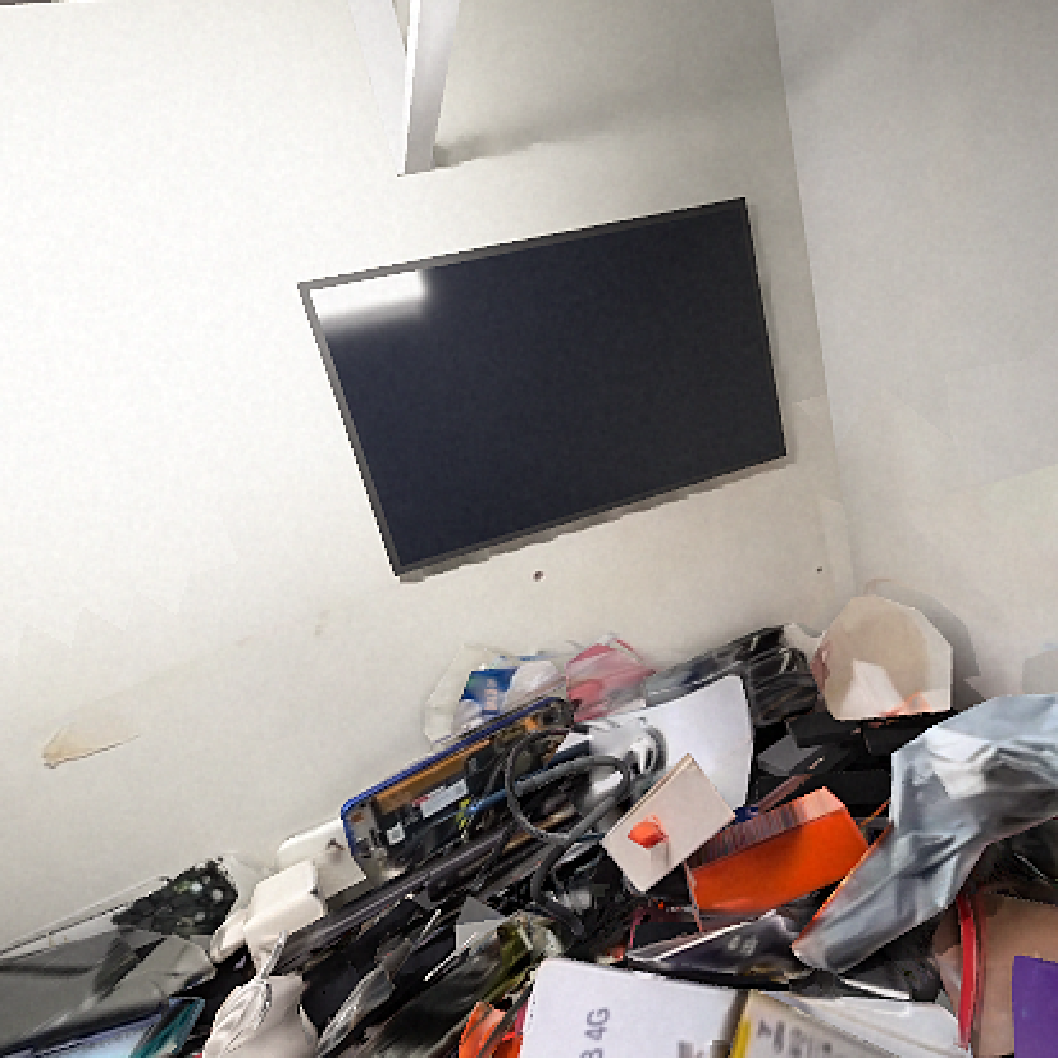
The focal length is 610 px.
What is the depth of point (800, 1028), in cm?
22.9
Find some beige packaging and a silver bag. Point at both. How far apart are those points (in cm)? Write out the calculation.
Beige packaging: at (903, 651), depth: about 39.4 cm
Silver bag: at (1056, 756), depth: about 25.5 cm
Difference in the image plane: about 3.1 cm
Depth difference = 39.4 - 25.5 = 13.9 cm
Distance = sqrt(difference in the image plane^2 + depth difference^2) = sqrt(3.1^2 + 13.9^2) = 14.2 cm
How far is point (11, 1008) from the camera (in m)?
0.329
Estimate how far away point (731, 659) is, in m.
0.456
